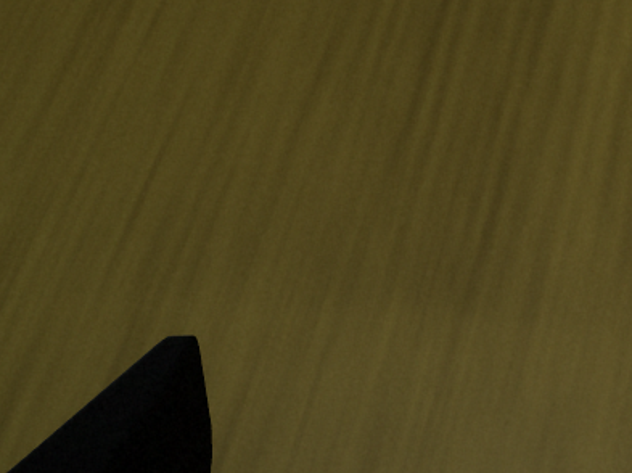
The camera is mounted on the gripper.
To line up with the point at (336, 367), the gripper must shift left.
From the wrist cam's viewpoint, getting the tool on the point at (455, 431) means going down.
The side offset from the fingertips to the point at (476, 219) works out to 6 mm right.
For the fingertips to be even with the point at (476, 219), the arm must advance 77 mm.
The forward distance from the fingertips along the approach axis to the point at (336, 367) is 56 mm.
